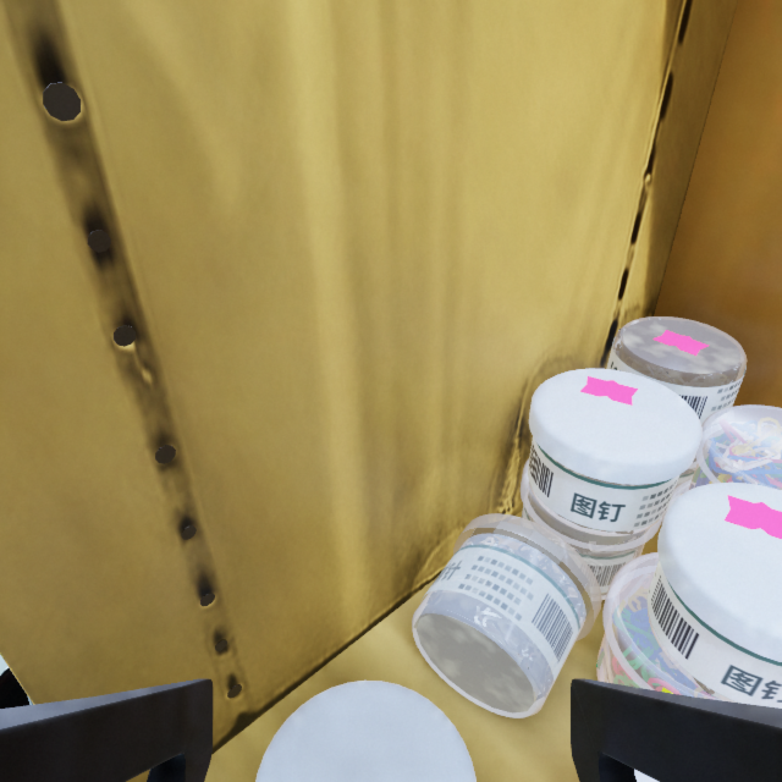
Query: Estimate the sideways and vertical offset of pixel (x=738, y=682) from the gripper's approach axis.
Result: right 9.3 centimeters, down 1.7 centimeters
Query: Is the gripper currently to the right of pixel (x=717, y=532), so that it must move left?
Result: no
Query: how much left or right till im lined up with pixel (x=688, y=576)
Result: right 7.9 centimeters
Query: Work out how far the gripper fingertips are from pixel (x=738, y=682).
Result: 10.6 centimeters
